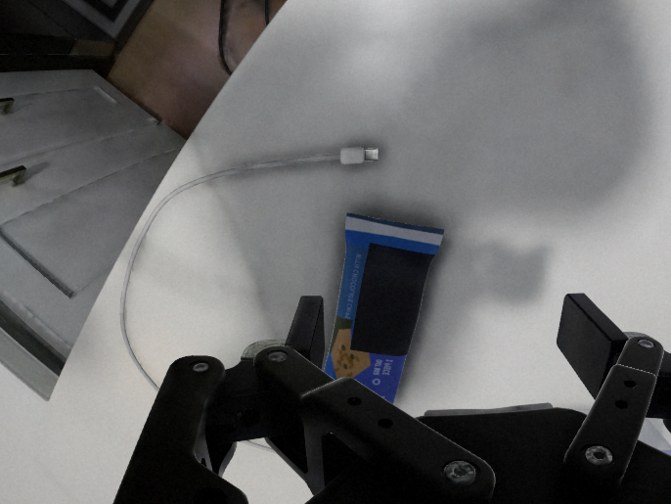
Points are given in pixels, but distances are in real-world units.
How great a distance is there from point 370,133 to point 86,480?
367 mm

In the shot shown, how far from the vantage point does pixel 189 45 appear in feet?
3.493

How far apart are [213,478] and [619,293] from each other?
0.861ft

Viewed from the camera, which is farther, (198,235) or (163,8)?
(163,8)

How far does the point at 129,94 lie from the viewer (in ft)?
3.658

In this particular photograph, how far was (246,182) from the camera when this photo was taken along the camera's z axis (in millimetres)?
242

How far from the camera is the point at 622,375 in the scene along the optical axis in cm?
9.0

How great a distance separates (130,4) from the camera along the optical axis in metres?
1.026

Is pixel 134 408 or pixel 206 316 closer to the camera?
pixel 206 316

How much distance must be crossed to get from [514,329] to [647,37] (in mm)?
185

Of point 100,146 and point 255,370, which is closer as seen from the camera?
point 255,370

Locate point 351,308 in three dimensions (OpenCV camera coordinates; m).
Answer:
(0.008, 0.030, 0.250)

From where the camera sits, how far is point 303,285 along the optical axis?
261mm

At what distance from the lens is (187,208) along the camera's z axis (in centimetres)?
25.0

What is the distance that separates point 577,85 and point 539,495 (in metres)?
0.212

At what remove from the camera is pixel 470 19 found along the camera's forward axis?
0.206 meters

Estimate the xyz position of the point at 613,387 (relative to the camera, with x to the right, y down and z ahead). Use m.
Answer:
(0.059, 0.030, 0.087)
